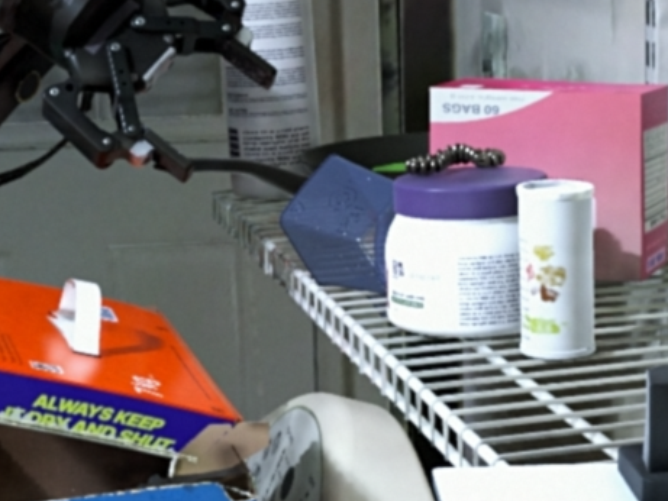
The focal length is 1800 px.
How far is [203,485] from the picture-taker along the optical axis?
3.242ft

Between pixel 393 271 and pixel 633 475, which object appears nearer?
pixel 633 475

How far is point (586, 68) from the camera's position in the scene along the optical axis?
1.577 m

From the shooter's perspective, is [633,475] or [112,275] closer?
[633,475]

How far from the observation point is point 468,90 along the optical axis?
1.167 meters

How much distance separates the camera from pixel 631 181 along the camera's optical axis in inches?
44.42

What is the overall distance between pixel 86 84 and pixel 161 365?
0.206 metres

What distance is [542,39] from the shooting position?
5.512ft

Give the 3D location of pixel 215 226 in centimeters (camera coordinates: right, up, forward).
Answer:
(-18.1, 3.6, 273.7)

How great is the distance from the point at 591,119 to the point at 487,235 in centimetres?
16.7

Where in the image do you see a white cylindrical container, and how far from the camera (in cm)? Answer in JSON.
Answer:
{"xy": [549, 226], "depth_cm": 94.9}

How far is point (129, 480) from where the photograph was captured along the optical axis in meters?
1.274

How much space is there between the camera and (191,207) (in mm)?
2730

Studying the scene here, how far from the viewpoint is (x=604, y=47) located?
1530 mm

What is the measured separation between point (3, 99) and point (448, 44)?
81.3cm

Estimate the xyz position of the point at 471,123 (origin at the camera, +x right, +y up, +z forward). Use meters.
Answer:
(0.089, 0.082, 1.169)

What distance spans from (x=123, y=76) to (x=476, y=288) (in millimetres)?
295
